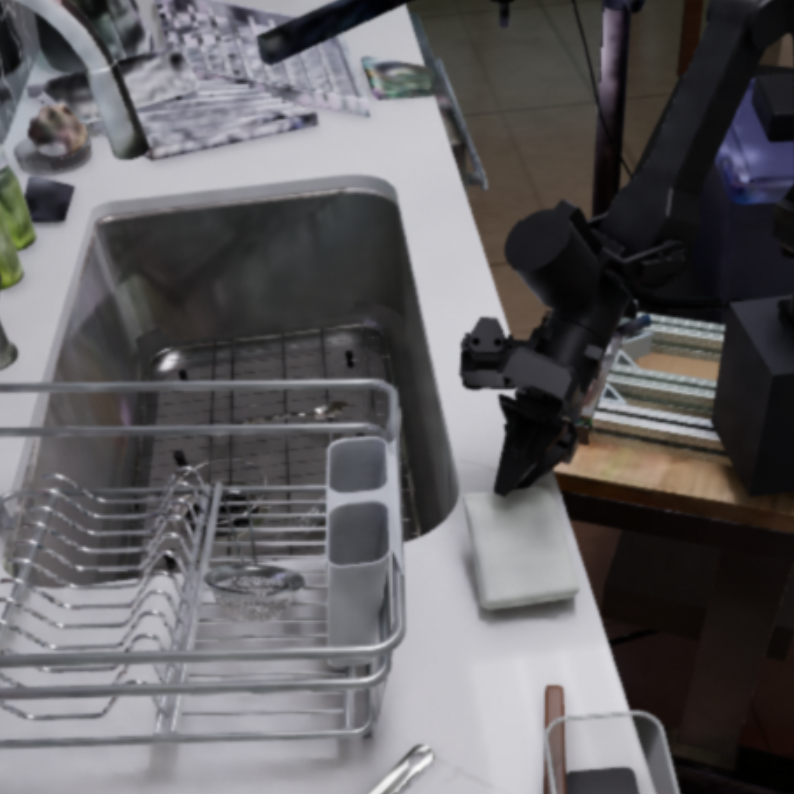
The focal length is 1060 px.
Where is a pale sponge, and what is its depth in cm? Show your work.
Position in the image: (505, 572)
Edge pixels: (473, 554), (565, 537)
Apparent span = sqrt((565 - 473)^2 + (554 - 537)^2) = 94 px
Physical span: about 7.7 cm
Depth = focal length * physical span / apparent span = 1060 * 7.7 / 94 = 86.8 cm
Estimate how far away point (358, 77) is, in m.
1.606
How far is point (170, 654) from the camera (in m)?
0.666
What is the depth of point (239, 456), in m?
1.364
